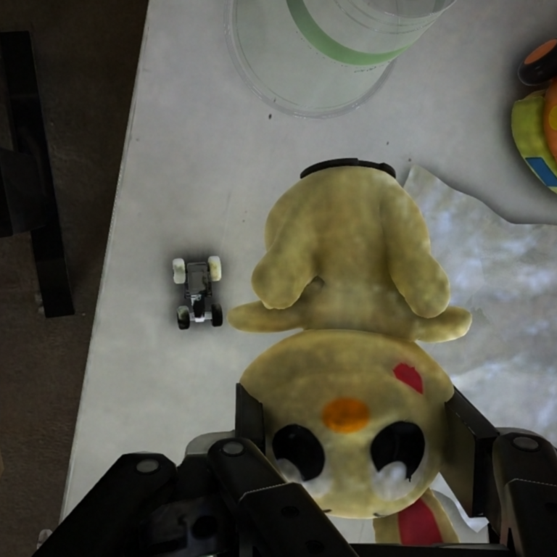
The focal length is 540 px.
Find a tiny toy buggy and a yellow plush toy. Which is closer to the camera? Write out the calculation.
Tiny toy buggy: pixel (201, 289), depth ≈ 28.5 cm
Yellow plush toy: pixel (360, 373), depth ≈ 13.1 cm
Depths: 13.1 < 28.5
Closer: yellow plush toy
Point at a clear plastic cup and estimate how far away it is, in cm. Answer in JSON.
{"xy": [285, 51], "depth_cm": 23.9}
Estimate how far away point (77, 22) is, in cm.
124.6
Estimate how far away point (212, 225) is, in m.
0.292
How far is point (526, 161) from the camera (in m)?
0.302
